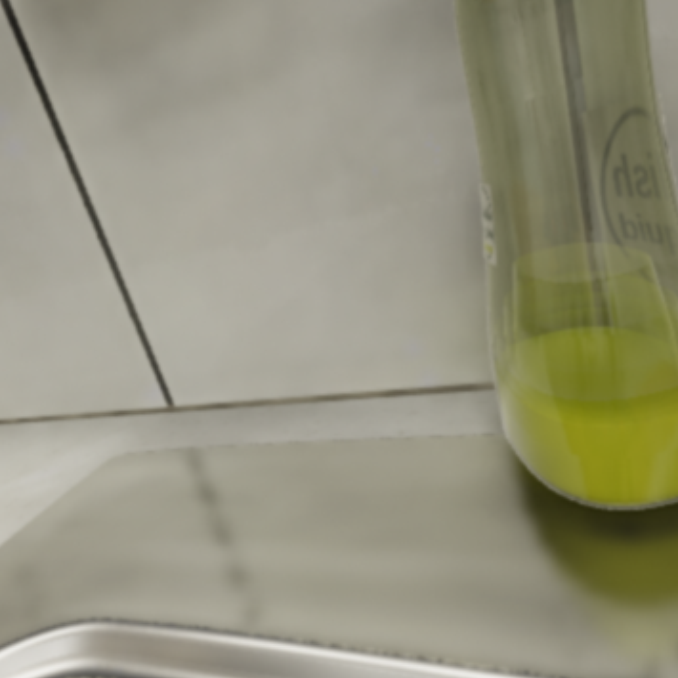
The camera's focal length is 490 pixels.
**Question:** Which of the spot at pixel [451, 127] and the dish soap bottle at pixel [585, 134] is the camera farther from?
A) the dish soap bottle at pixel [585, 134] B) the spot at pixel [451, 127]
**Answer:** B

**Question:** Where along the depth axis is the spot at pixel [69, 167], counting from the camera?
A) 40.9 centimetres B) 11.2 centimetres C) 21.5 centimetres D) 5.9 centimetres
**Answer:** C

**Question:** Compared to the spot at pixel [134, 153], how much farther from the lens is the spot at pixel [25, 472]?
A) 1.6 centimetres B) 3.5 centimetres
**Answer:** B

